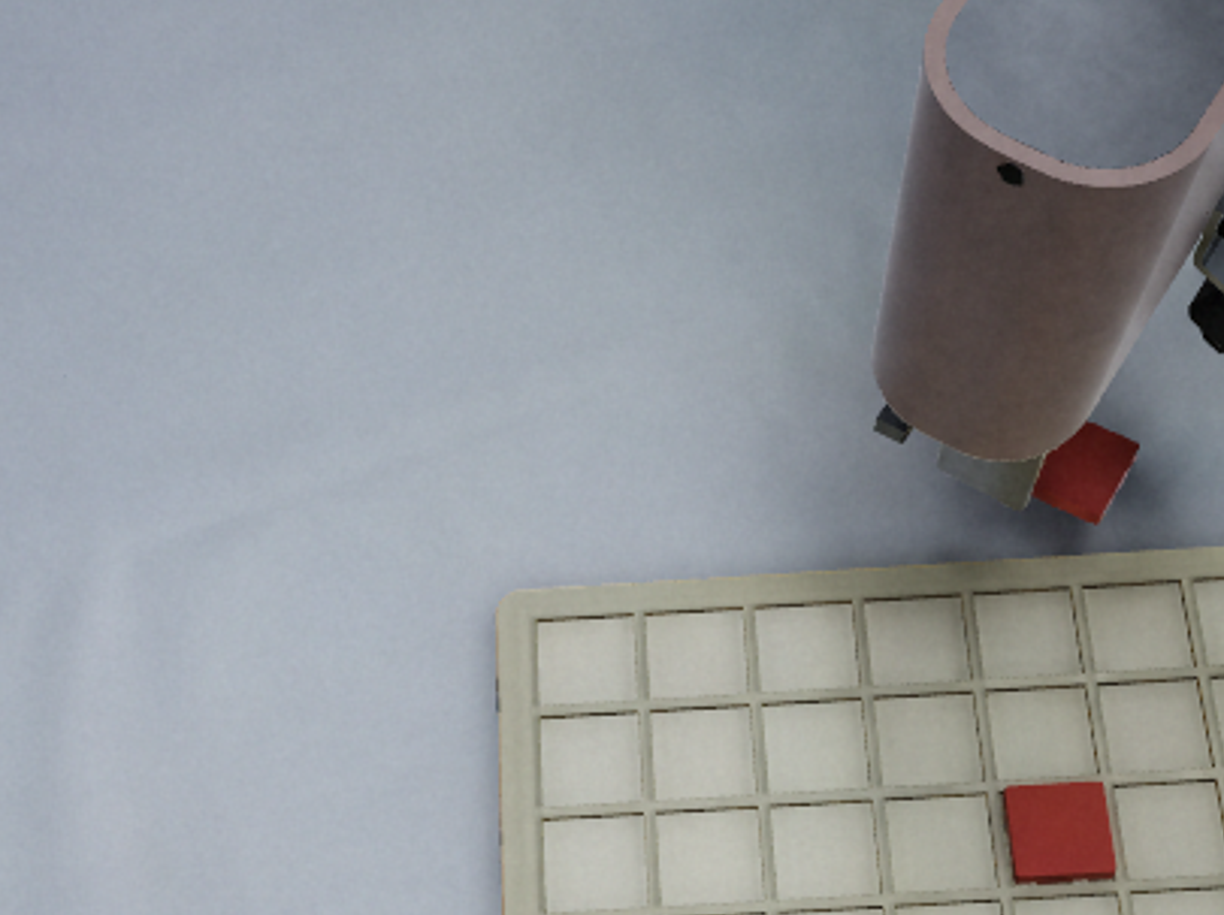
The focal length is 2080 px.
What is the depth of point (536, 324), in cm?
61.4
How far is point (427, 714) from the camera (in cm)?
56.2
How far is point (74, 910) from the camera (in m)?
0.543
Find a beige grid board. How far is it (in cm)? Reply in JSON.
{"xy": [690, 889], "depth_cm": 53.2}
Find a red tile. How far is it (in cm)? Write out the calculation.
Location: (1050, 844)
Edge pixels: (1006, 836), (1111, 829)
Span in the image = √((1111 − 1006)² + (836 − 829)²) = 105 px
Real span ≈ 2.7 cm
Depth = focal length × real span ÷ span in the image = 2080 × 2.7 ÷ 105 = 53.5 cm
